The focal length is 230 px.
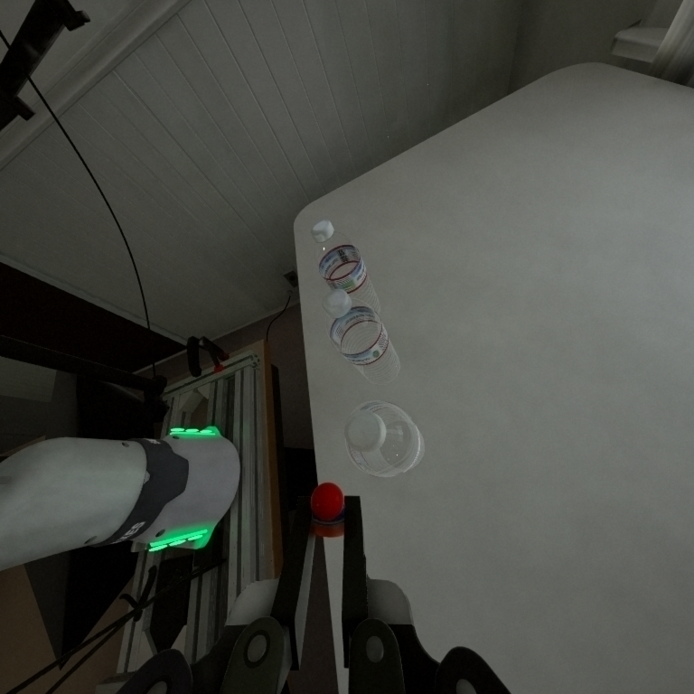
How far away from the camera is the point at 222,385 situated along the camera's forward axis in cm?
50.0

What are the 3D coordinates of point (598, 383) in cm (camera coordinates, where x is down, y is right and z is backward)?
(4.4, 30.2, -27.1)

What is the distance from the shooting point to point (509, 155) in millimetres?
484

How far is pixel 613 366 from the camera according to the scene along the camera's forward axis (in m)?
0.27

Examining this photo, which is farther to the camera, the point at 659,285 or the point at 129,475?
the point at 659,285

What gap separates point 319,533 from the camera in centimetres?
10.2

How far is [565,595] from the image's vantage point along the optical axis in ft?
0.70

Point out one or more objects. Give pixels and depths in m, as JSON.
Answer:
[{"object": "water bottle", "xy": [375, 358], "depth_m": 0.274}]

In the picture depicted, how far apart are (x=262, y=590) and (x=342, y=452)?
29.3 centimetres

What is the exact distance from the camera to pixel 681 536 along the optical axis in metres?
0.20

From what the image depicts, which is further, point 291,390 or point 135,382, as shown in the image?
point 291,390

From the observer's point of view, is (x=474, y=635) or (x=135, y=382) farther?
(x=135, y=382)

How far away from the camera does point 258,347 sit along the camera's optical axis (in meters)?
0.56

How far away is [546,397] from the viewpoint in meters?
0.28

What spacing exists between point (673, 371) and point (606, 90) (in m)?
0.61

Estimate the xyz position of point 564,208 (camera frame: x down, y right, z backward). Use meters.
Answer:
(-0.236, 0.370, -0.385)

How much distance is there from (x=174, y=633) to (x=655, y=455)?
25.72 inches

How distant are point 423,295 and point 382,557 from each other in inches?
15.29
